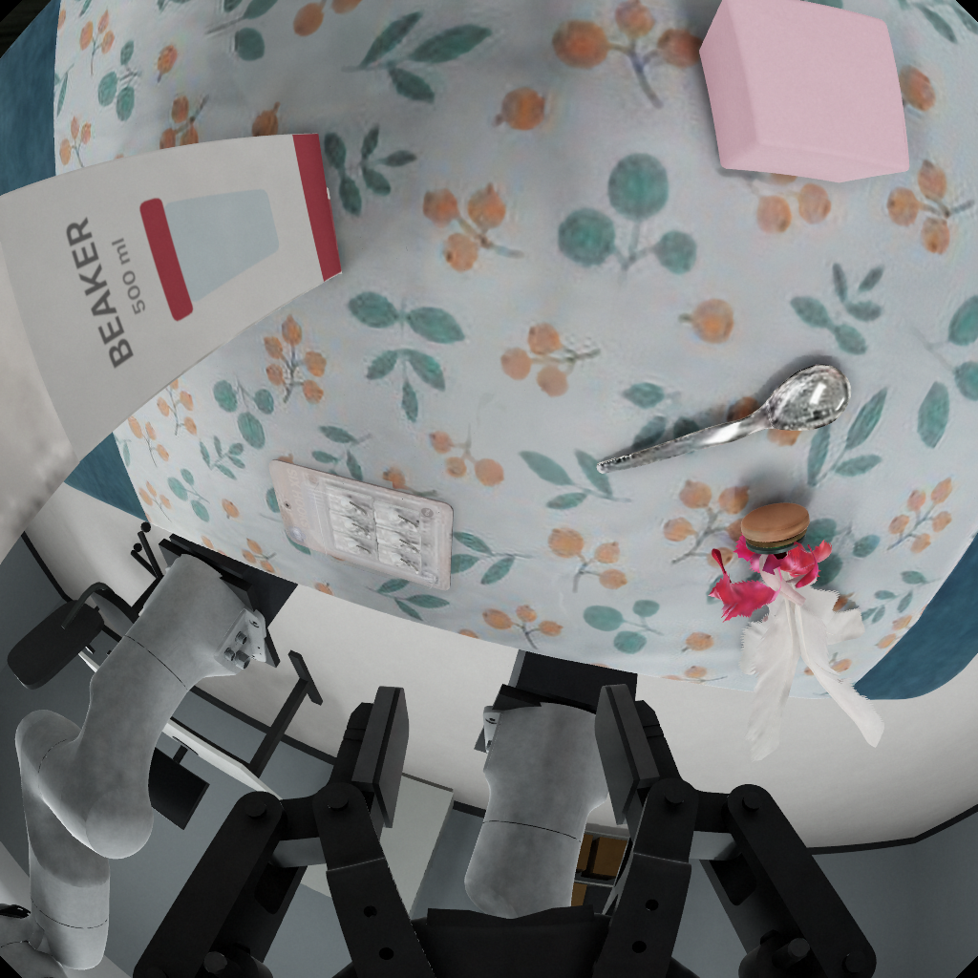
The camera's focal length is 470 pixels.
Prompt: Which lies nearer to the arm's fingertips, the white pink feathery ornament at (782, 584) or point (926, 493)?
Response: The white pink feathery ornament at (782, 584)

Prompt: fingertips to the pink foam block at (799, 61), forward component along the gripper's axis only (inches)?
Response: 1.5 inches

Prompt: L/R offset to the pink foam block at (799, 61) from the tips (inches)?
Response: 4.3 inches to the right

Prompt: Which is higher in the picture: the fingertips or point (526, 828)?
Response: The fingertips

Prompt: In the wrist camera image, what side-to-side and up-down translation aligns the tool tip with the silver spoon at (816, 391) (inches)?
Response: 7.3 inches to the right, 3.4 inches up

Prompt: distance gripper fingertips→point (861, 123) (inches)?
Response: 9.7 inches

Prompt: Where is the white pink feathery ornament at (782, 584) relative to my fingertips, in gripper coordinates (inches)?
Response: 7.1 inches to the right, 1.4 inches down, 4.6 inches forward

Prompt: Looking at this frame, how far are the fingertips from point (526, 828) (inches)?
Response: 14.3 inches

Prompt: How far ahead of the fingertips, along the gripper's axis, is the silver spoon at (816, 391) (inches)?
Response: 5.0 inches

